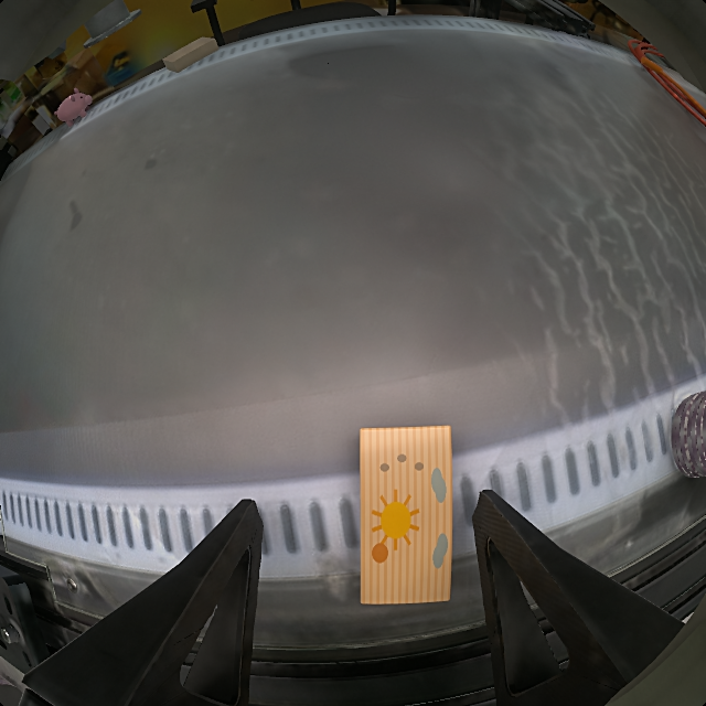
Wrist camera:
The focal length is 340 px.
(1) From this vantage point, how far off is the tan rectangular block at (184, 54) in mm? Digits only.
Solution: 206
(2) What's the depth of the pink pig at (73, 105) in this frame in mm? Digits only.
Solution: 204
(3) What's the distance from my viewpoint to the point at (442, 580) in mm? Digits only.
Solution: 87
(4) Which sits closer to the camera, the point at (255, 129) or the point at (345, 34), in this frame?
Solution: point at (255, 129)
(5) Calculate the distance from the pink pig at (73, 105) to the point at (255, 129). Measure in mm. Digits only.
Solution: 265
